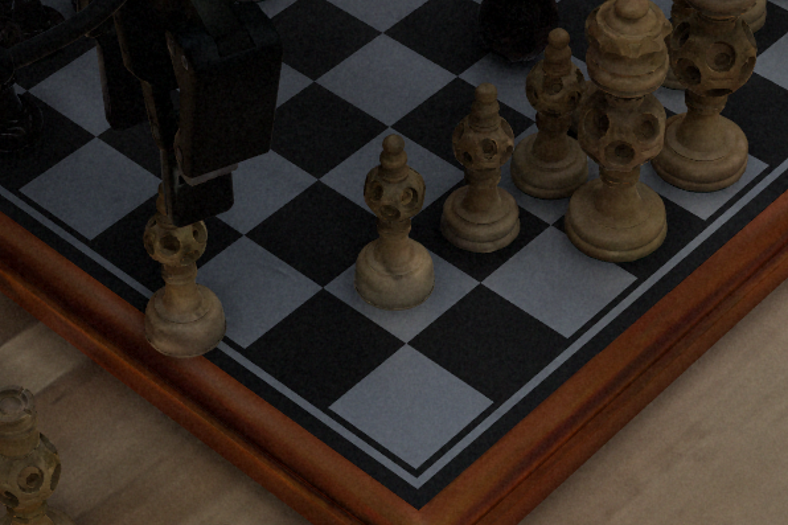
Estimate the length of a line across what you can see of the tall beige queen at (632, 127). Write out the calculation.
True size ≈ 3.0 cm
Endpoints: (577, 126), (664, 128)
Size in pixels = √((664 − 577)² + (128 − 126)²) = 87 px
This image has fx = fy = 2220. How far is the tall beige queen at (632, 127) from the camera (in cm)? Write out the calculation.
Depth = focal length × true size / size in pixels = 2220 × 3.0 / 87 = 76.6 cm
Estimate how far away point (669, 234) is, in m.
0.803
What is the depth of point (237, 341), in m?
0.772
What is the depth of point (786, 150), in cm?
83.2
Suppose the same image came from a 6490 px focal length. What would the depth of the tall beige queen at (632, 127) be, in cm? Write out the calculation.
Depth = focal length × true size / size in pixels = 6490 × 3.0 / 87 = 223.8 cm
